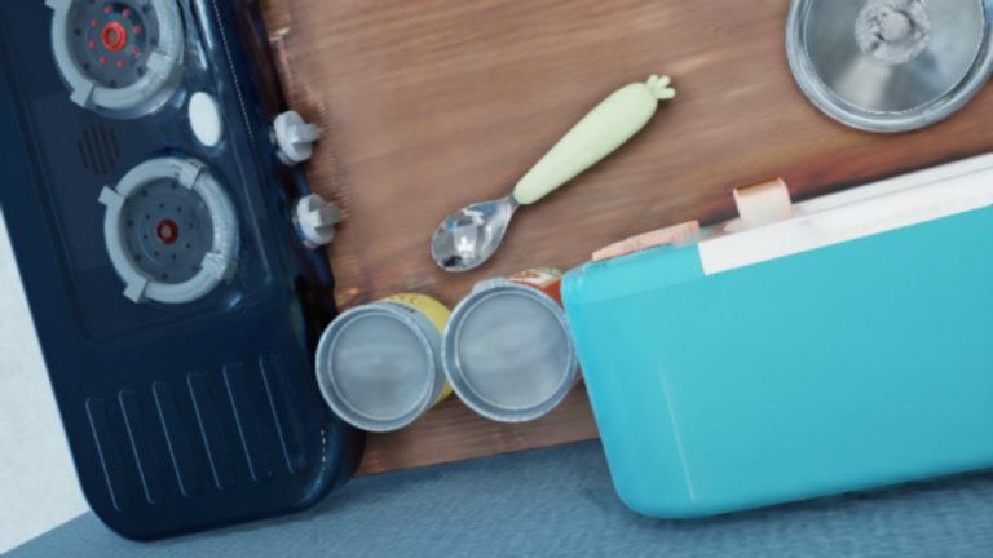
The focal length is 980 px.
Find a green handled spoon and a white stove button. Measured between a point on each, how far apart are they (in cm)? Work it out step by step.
Green handled spoon: pixel (462, 244), depth ~ 53.7 cm
White stove button: pixel (204, 124), depth ~ 53.0 cm
Offset in the image plane ~ 15.3 cm
Depth offset = 53.7 - 53.0 = 0.7 cm
Straight-line distance = sqrt(offset in the image plane**2 + depth offset**2) = sqrt(15.3**2 + 0.7**2) = 15.3 cm
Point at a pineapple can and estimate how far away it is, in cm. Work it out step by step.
Position in the image: (369, 372)
Edges: (381, 299), (386, 431)
Span in pixels = sqrt((386 - 381)**2 + (431 - 299)**2) = 132 px
Physical span ~ 6.8 cm
Distance = focal length * physical span / span in pixels = 980 * 6.8 / 132 = 50.5 cm
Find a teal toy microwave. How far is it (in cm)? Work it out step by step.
Position in the image: (846, 296)
Edges: (770, 179), (813, 500)
Span in pixels = sqrt((813 - 770)**2 + (500 - 179)**2) = 324 px
Physical span ~ 12.2 cm
Distance = focal length * physical span / span in pixels = 980 * 12.2 / 324 = 36.9 cm
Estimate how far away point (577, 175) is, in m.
0.524
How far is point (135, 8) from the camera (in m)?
0.536
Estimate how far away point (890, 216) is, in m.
0.342
